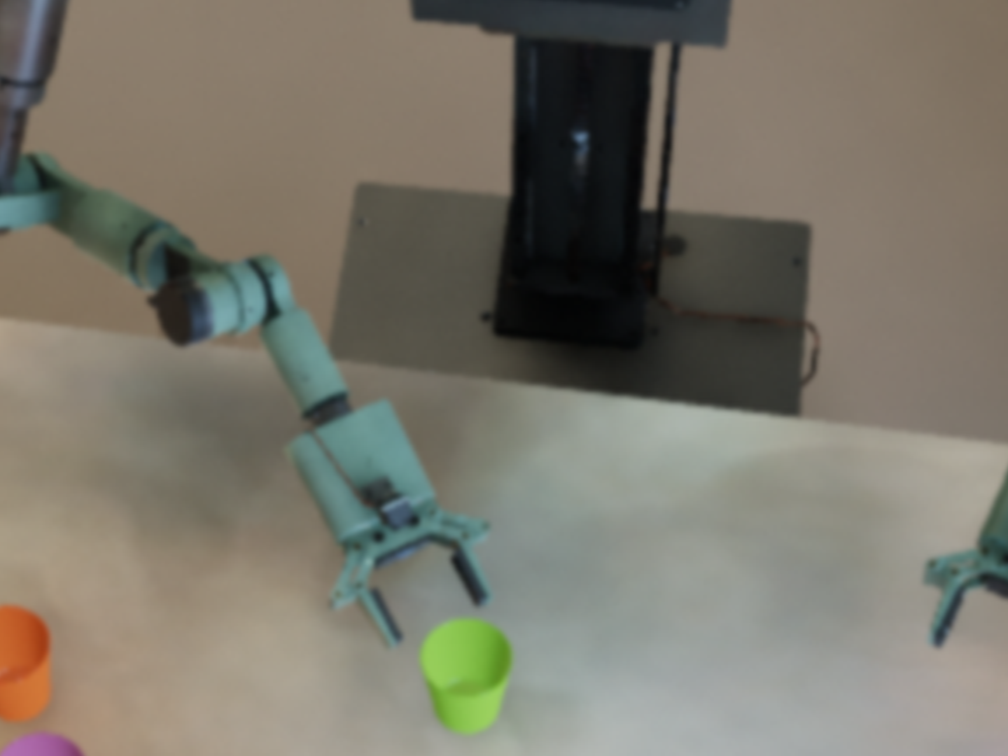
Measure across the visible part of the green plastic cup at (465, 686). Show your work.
Real size ≈ 9.8 cm
Endpoints: (465, 620), (465, 734)
Apparent size = 734 - 620 = 114 px
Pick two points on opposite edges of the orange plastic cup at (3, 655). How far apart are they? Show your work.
Real size ≈ 9.7 cm
Endpoints: (3, 606), (3, 720)
Apparent size = 720 - 606 = 114 px
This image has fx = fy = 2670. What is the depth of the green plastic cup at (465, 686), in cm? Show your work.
Depth = focal length × real size / apparent size = 2670 × 9.8 / 114 = 229.5 cm
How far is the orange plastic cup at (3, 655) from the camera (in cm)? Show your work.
Depth = focal length × real size / apparent size = 2670 × 9.7 / 114 = 227.2 cm
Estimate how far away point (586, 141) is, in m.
2.77
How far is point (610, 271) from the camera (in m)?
2.97
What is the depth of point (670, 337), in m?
3.00
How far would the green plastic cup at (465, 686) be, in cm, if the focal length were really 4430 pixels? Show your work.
Depth = focal length × real size / apparent size = 4430 × 9.8 / 114 = 380.8 cm
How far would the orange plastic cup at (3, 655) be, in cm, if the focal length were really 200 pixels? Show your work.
Depth = focal length × real size / apparent size = 200 × 9.7 / 114 = 17.0 cm
